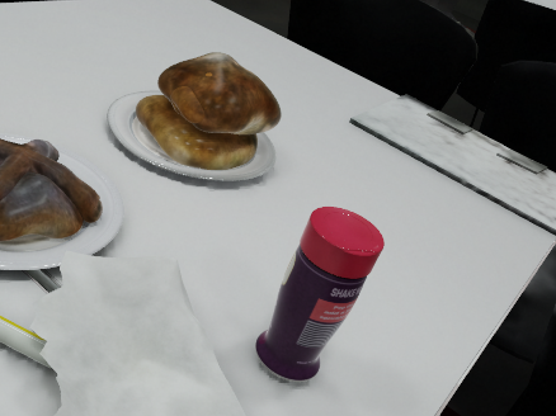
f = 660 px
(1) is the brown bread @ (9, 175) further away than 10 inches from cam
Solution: Yes
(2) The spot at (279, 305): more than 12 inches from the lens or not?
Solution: Yes
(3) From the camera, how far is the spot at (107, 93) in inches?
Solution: 29.4 inches from the camera.
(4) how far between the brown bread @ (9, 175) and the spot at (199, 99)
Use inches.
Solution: Straight line: 8.5 inches.
